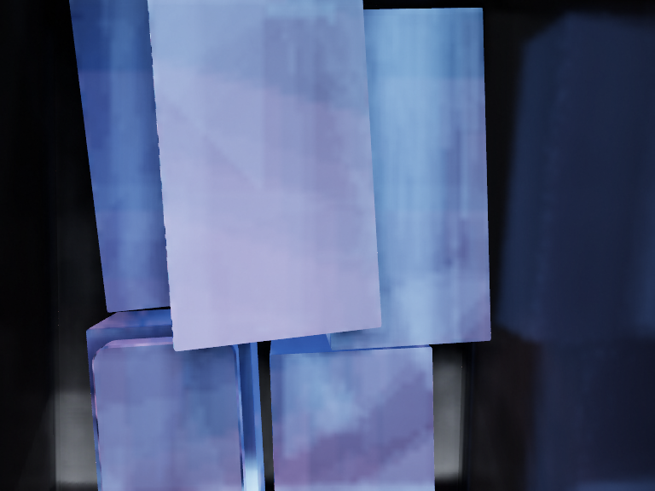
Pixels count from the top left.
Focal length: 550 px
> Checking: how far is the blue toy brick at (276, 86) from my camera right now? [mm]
80 mm
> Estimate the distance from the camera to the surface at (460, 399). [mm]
133 mm
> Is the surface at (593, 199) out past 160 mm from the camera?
no
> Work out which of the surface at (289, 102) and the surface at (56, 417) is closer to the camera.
the surface at (289, 102)
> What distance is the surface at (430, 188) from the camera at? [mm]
104 mm
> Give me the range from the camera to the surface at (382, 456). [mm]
107 mm
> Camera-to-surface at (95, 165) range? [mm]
100 mm
